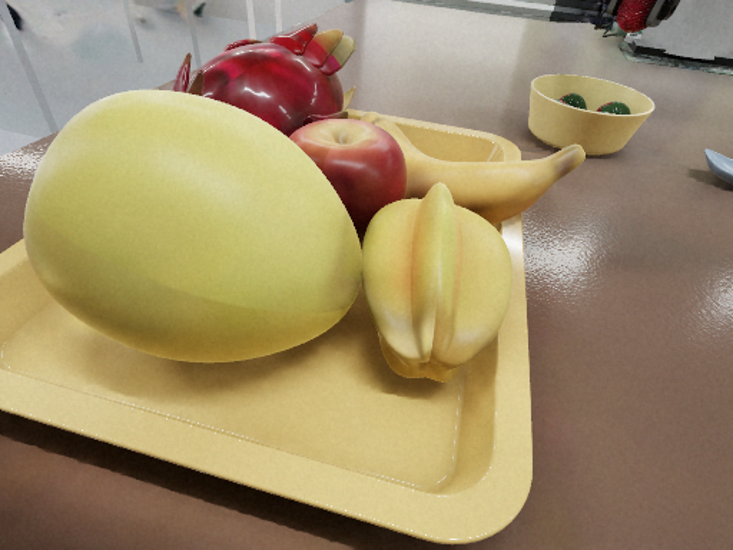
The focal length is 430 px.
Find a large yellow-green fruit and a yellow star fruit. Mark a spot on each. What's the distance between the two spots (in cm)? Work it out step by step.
Large yellow-green fruit: pixel (171, 219), depth ≈ 13.7 cm
Yellow star fruit: pixel (425, 275), depth ≈ 18.0 cm
Difference in the image plane ≈ 8.9 cm
Depth difference = 18.0 - 13.7 = 4.3 cm
Straight-line distance = √(difference in the image plane² + depth difference²) = √(8.9² + 4.3²) = 9.9 cm
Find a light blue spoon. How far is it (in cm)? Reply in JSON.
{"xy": [713, 158], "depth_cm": 41.0}
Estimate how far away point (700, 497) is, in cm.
18.0
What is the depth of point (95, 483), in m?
0.17
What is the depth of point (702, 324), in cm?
25.9
